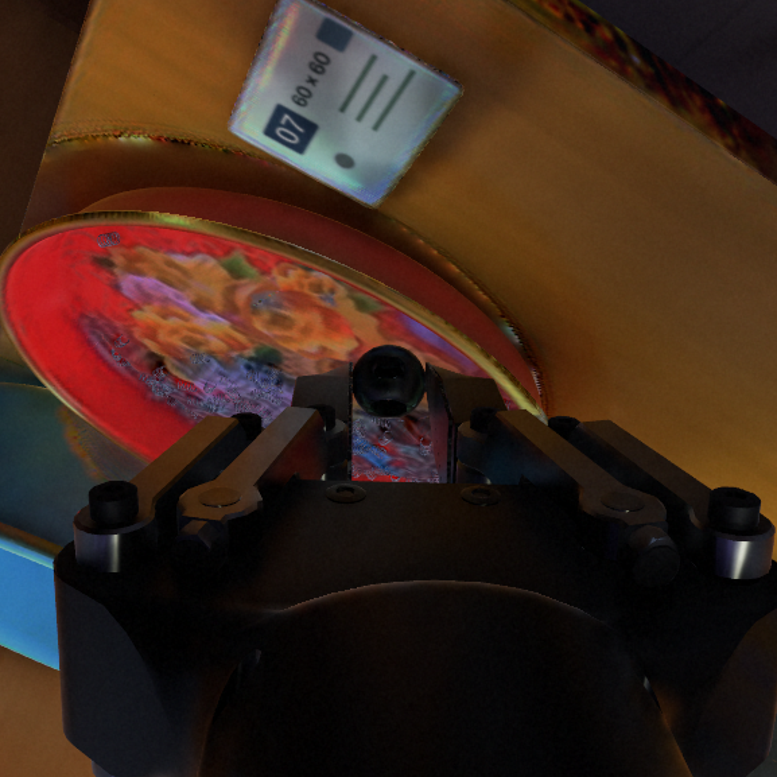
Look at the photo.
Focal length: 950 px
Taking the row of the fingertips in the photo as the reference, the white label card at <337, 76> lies above it.
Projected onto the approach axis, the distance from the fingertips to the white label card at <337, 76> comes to 0.028 m.
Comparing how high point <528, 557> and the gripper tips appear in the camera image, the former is lower.
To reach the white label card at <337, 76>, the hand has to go left.
